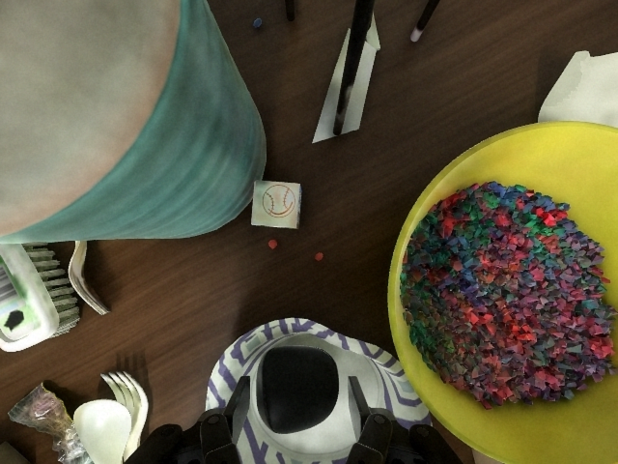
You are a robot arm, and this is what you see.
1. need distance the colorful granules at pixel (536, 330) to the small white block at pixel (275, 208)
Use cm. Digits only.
18.4
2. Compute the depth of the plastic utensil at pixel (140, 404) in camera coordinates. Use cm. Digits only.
18.3
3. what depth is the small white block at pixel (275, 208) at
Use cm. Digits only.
15.5
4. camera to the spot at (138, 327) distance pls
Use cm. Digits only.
18.6
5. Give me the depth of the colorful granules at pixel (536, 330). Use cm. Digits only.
15.1
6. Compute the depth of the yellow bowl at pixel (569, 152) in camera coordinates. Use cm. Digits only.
13.1
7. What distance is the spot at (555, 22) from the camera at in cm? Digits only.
18.4
